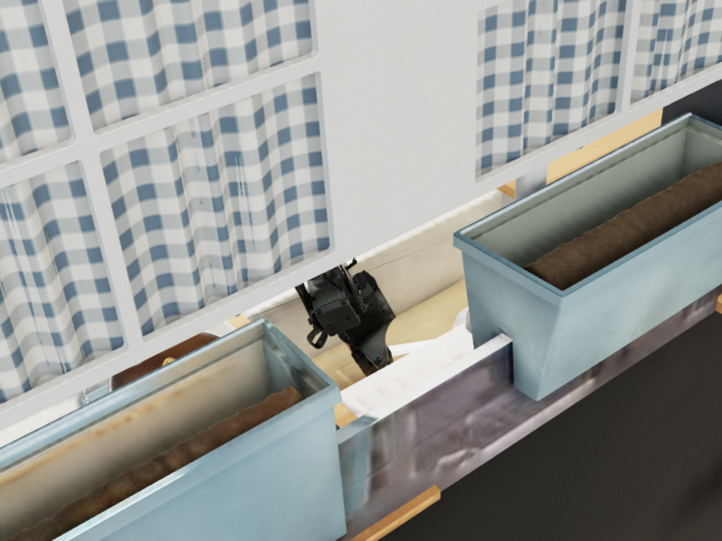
Query: Please give distance of the spot at (616,496) from the spot at (292,227). Answer in inches. Answer in a sentence.
Result: The direct distance between the spot at (616,496) and the spot at (292,227) works out to 20.7 inches.
Query: Please give distance of the spot at (557,280) from the spot at (230,405). Answer in inches. Answer in a sentence.
Result: The direct distance between the spot at (557,280) and the spot at (230,405) works out to 9.0 inches.
Query: Please give distance of the spot at (692,19) from the spot at (407,144). Answer in inches. Answer in a sentence.
Result: The direct distance between the spot at (692,19) and the spot at (407,144) works out to 10.6 inches.
Query: Please identify which of the spot at (292,227) and the spot at (616,496) is nearest the camera. Answer in a sentence.
Result: Comparing the spot at (292,227) and the spot at (616,496), the smaller distance from the camera belongs to the spot at (292,227).
Query: Estimate how far from the lens the spot at (239,151) is. Answer in inches. Answer in a sentence.
Result: Looking through the camera, the spot at (239,151) is about 19.5 inches away.
Query: how much further back is the spot at (557,280) compared to the spot at (407,144)
Answer in inches. Answer in a sentence.
Result: The front-to-back separation from the spot at (407,144) back to the spot at (557,280) is 4.4 inches.
